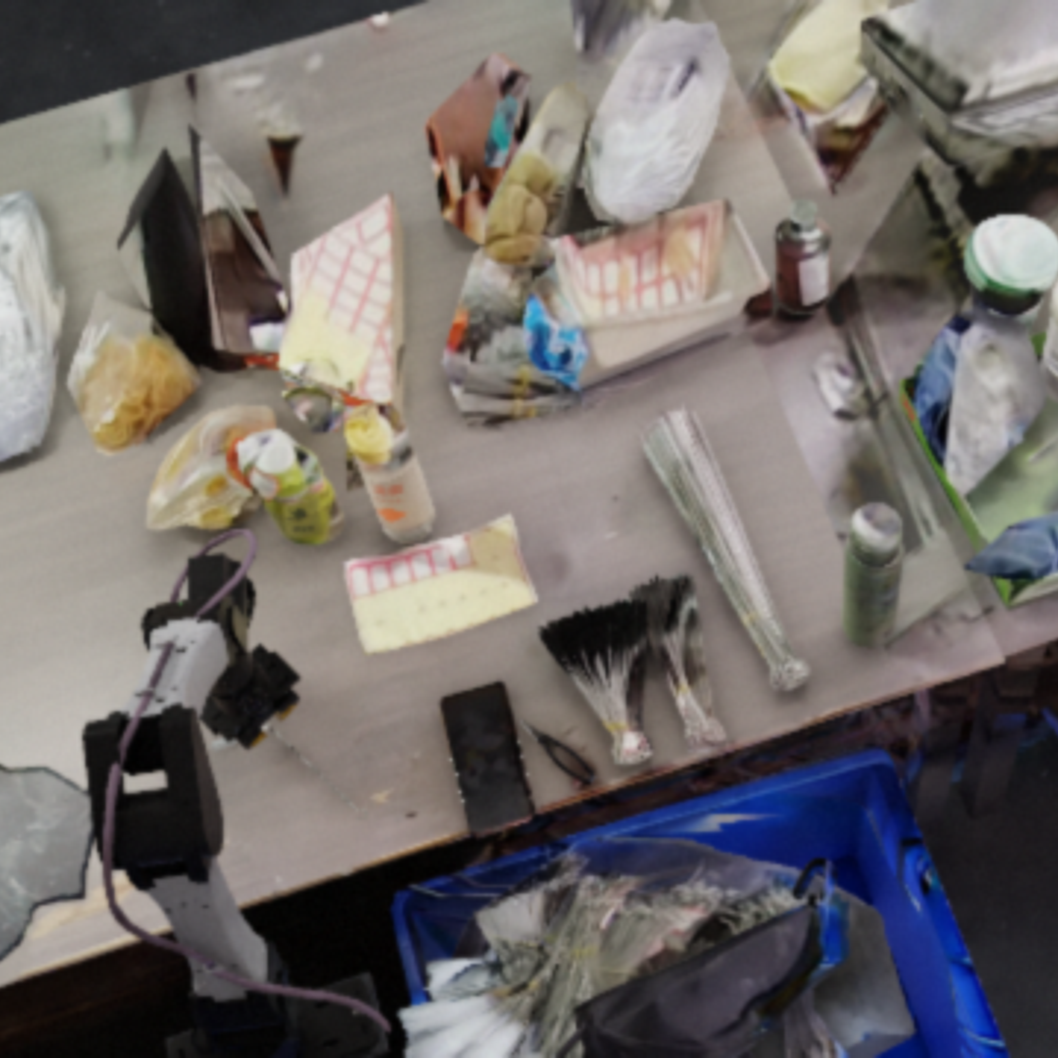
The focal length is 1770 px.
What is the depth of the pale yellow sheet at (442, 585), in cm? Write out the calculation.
Real size ≈ 20.1 cm
Opposite edges: (353, 611), (525, 562)
Size in the image = √((525 − 353)² + (611 − 562)²) = 179 px
Distance from the camera = focal length × real size ÷ size in the image = 1770 × 20.1 ÷ 179 = 198.8 cm
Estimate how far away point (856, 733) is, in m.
2.584
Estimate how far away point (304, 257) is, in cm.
213.5
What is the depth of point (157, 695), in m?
1.499
